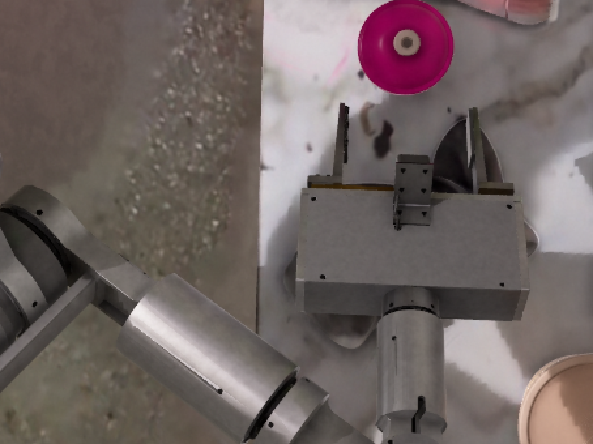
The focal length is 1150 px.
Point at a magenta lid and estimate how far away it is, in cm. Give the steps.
Position in the image: (418, 56)
Edge pixels: (358, 47), (454, 47)
Apparent size = 454 - 358 = 96 px
True size ≈ 7.8 cm
Distance from the camera = focal length · true size / apparent size = 1150 · 7.8 / 96 = 93.4 cm
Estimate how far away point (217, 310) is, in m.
0.810
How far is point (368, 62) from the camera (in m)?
0.932
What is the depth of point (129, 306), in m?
0.834
